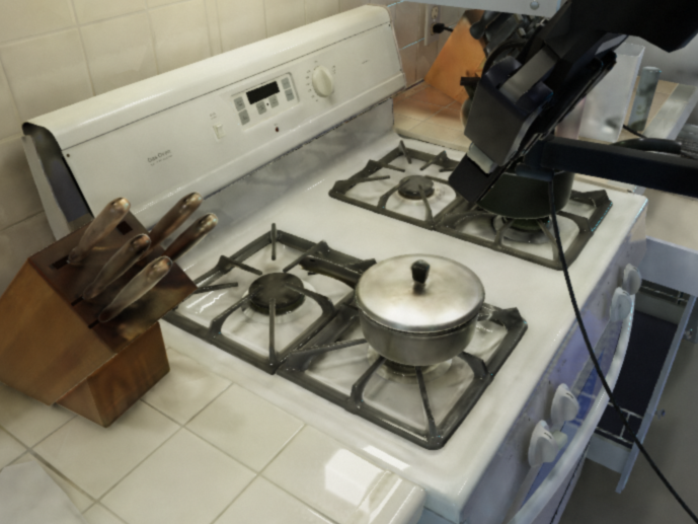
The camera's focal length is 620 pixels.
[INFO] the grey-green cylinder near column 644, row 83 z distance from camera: 129.4cm
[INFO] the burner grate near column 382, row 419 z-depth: 69.6cm
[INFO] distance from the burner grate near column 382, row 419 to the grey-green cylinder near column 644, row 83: 101.5cm
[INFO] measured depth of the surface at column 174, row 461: 65.5cm
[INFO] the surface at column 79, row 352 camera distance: 60.7cm
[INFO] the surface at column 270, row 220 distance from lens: 108.5cm
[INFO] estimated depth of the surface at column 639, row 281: 100.0cm
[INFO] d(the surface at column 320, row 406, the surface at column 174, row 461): 17.0cm
